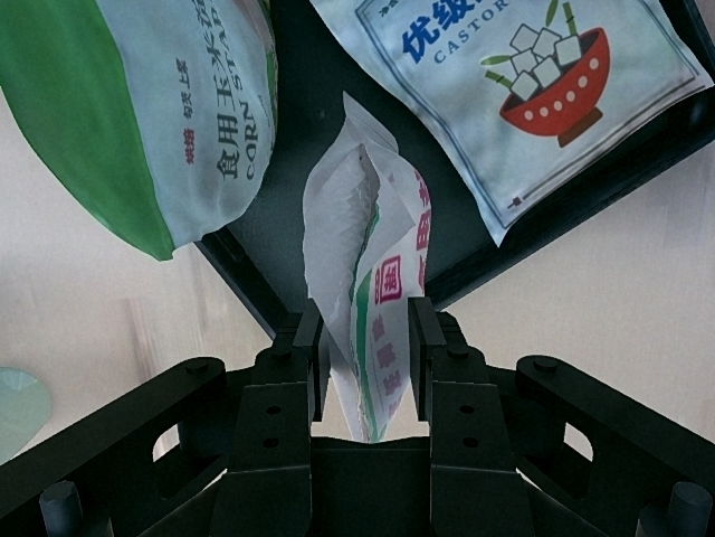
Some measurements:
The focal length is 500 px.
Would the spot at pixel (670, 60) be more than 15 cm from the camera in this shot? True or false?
True.
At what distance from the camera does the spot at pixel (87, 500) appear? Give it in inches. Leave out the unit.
3.3
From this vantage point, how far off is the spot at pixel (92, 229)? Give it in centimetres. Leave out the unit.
31.0
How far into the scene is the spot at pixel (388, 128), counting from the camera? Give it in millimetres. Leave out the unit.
288
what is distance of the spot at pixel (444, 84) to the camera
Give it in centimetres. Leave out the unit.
24.6
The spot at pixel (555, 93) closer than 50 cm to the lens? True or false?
True.
